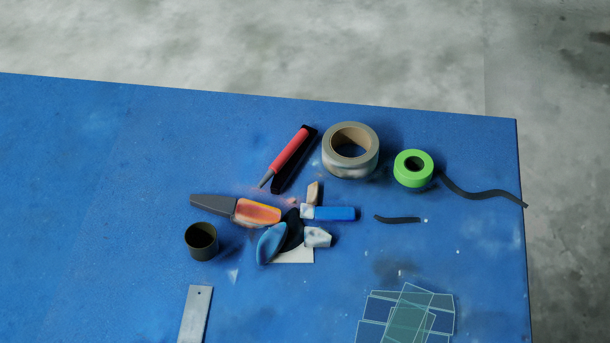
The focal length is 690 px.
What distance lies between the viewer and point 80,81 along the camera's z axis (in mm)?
1417

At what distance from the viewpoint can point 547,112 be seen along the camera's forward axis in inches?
93.57

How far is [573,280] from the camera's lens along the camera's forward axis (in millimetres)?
1981

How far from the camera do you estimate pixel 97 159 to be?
4.231ft

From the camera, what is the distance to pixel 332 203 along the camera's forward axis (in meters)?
1.222

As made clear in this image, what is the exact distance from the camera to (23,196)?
1.241 m

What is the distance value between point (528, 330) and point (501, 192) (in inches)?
10.32

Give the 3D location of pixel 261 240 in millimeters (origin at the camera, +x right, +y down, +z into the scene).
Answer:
(-72, 115, 1149)

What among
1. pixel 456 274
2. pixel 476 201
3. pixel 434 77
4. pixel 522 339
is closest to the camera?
pixel 522 339

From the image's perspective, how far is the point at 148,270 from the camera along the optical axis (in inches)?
45.04

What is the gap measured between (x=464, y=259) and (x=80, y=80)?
33.22 inches

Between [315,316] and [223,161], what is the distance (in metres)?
0.356

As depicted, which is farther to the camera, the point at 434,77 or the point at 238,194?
the point at 434,77

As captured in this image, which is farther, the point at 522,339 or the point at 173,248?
the point at 173,248

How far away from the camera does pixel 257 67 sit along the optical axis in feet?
8.303

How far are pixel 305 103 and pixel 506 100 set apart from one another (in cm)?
126.3

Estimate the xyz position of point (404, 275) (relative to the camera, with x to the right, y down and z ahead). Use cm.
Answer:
(16.4, 17.1, 113.1)
